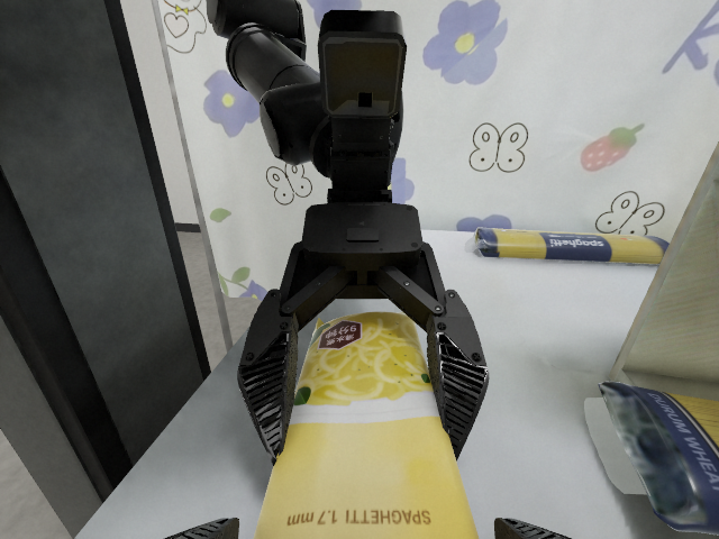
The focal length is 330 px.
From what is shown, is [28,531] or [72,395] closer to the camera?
[72,395]

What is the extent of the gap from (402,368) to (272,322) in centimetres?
8.1

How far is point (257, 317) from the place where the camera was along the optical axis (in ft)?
0.632

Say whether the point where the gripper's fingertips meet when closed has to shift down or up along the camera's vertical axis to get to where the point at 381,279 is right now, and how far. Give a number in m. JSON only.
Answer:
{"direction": "up", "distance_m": 0.092}

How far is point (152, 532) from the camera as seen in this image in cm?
17.0

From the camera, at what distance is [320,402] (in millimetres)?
173

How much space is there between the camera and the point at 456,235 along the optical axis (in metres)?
0.603

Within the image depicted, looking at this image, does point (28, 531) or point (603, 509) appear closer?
point (603, 509)

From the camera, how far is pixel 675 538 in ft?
0.549

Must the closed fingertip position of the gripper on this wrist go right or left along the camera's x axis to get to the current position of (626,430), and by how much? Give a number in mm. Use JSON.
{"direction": "right", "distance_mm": 152}

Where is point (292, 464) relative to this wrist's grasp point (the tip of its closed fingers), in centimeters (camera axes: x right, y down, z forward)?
(-3.2, -1.2, 0.6)

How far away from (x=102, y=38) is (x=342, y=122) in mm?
189

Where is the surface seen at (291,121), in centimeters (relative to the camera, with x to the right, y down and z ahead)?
(-6.5, -14.0, 31.0)

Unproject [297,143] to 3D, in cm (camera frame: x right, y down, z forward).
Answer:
(-6.1, -12.5, 32.2)

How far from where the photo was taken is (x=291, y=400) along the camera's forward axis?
0.590 feet

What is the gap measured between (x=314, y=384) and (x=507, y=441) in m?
0.137

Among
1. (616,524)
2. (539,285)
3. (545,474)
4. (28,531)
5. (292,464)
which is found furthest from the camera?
(28,531)

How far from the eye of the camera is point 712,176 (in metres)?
0.193

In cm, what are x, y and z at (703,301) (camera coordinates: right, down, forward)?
(23.6, 2.2, 22.3)

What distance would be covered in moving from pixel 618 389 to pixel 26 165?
0.391 m

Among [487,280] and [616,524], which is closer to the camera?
[616,524]

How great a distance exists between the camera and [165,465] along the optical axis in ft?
0.666

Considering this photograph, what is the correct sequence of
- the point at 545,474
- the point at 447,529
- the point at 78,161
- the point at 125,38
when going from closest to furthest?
the point at 447,529
the point at 545,474
the point at 78,161
the point at 125,38

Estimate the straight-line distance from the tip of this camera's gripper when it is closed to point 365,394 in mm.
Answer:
48

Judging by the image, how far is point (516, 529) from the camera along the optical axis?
0.107 meters

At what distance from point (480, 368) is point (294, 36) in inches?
20.74

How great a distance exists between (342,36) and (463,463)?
25.3cm
